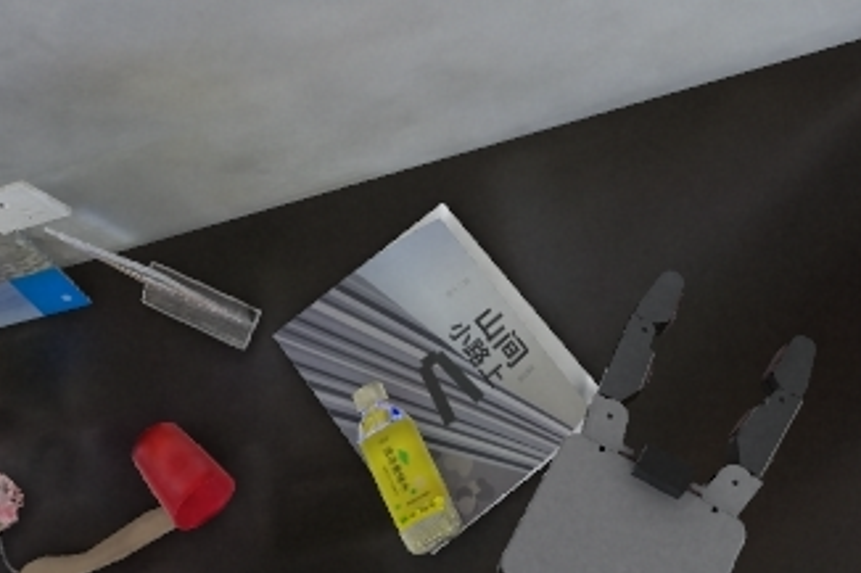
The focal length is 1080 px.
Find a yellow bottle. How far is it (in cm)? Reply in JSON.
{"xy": [423, 513], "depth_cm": 103.7}
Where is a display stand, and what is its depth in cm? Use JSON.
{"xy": [186, 307], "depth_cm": 123.7}
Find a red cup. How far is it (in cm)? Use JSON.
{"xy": [188, 500], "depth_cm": 116.8}
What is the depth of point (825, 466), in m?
0.999
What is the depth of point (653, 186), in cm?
111.7
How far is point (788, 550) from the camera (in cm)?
98.9
